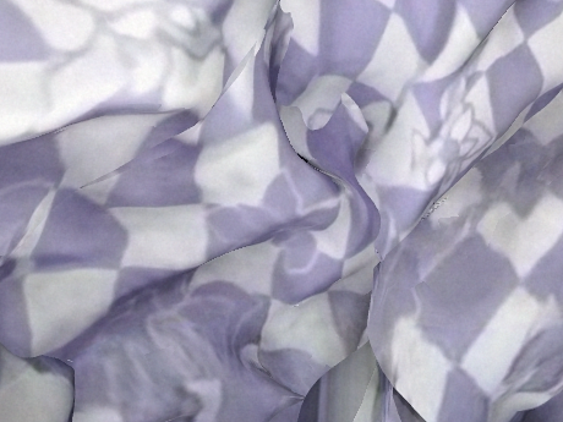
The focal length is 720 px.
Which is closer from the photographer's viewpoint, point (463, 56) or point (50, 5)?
point (50, 5)

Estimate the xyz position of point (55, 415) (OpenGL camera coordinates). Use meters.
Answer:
(-0.036, -0.033, -0.119)

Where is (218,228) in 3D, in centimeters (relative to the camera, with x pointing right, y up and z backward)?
(-1.1, -0.3, -12.1)

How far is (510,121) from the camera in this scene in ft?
0.467

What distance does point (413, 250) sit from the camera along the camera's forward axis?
0.128 metres

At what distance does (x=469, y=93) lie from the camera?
0.135m

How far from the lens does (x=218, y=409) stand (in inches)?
5.33

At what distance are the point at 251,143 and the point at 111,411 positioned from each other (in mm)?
54

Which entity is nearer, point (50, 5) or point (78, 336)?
point (50, 5)

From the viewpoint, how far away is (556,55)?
5.63 inches

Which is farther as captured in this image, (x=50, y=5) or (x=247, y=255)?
(x=247, y=255)

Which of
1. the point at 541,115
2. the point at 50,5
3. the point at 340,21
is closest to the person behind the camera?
the point at 50,5

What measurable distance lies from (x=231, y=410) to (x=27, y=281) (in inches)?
1.74

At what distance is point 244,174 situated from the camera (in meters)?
0.112

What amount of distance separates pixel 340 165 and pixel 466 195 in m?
0.024

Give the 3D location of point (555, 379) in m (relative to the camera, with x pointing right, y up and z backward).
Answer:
(0.045, -0.028, -0.118)

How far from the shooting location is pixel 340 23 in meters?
0.127

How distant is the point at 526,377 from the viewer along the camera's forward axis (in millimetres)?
113

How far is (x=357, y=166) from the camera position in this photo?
0.141 meters

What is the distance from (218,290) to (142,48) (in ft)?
0.185

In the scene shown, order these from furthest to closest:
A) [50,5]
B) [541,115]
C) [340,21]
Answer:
[541,115], [340,21], [50,5]
